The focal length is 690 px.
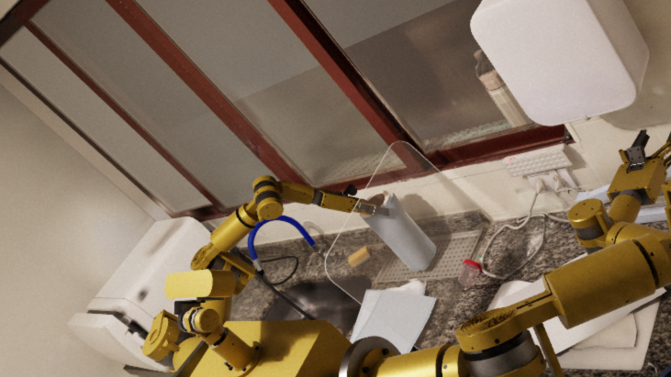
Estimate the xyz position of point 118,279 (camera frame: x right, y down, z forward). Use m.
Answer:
(-0.854, 0.361, 2.811)

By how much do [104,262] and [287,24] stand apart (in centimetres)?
161.3

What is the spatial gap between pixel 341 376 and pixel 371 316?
1.074 metres

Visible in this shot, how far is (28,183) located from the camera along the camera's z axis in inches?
111.98

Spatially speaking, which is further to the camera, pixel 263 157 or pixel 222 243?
pixel 263 157

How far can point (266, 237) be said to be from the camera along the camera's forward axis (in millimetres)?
2768

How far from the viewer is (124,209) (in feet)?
10.099

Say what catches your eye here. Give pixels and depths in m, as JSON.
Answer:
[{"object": "clear acrylic sheet", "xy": [422, 245], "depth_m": 1.837}, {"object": "tap", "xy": [251, 234], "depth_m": 2.279}, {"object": "white power cord", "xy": [531, 215], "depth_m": 1.817}]

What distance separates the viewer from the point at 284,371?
1.090 metres

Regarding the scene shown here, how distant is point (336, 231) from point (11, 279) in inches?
50.54

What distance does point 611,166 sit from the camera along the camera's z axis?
162.6 cm

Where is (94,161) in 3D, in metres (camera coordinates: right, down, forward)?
(-1.011, -0.110, 3.013)

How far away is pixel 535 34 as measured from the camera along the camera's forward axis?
4.245 feet

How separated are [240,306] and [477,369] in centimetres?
191.1

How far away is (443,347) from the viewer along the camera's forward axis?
0.984m

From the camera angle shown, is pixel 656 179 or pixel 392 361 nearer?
pixel 392 361

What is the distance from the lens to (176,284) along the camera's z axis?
3.824ft

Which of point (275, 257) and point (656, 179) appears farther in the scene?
point (275, 257)
